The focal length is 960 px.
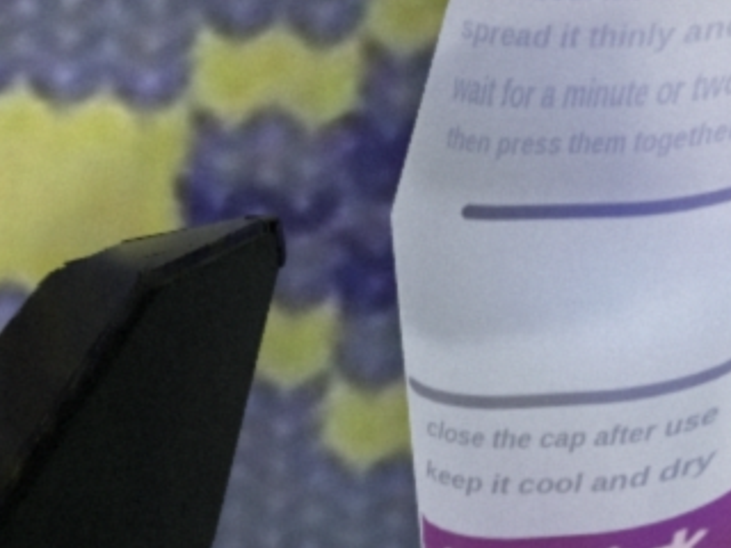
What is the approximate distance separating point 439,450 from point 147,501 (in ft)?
0.14

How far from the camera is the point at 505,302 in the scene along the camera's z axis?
0.10 metres

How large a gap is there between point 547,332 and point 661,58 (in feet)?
0.10

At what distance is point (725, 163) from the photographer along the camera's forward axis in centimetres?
9.7

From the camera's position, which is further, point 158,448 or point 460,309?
point 460,309

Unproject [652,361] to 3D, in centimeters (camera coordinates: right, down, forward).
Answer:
(3.1, 1.0, 10.2)

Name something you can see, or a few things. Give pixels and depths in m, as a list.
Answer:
- white glue tube (560, 108): 0.097 m

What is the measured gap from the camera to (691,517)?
107 millimetres

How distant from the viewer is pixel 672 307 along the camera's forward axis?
10.1 centimetres

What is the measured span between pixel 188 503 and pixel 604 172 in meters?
0.05

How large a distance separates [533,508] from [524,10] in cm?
5.4

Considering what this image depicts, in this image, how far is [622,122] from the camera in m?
0.10

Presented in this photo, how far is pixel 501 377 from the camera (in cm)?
10.5

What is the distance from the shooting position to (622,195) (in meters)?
0.10

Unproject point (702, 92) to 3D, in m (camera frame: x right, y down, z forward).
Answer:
(0.035, -0.019, 0.095)

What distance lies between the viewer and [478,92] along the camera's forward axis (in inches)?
3.89

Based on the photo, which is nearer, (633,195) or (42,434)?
(42,434)
